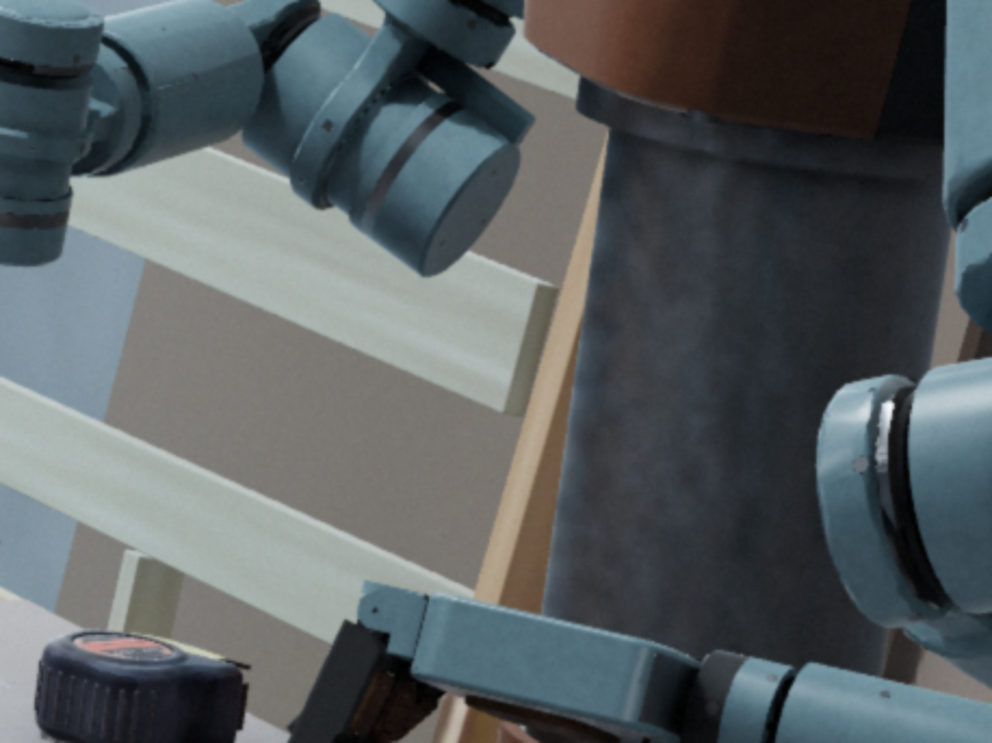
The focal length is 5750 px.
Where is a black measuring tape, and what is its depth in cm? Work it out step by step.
Location: (122, 676)
Edge pixels: (37, 683), (244, 711)
Span in pixels = √((244 − 37)² + (711 − 683)²) = 209 px
Real span ≈ 8.1 cm
Distance = focal length × real span / span in pixels = 5750 × 8.1 / 209 = 222.8 cm
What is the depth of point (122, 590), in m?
3.935
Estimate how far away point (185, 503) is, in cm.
386.0
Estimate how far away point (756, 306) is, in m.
2.164
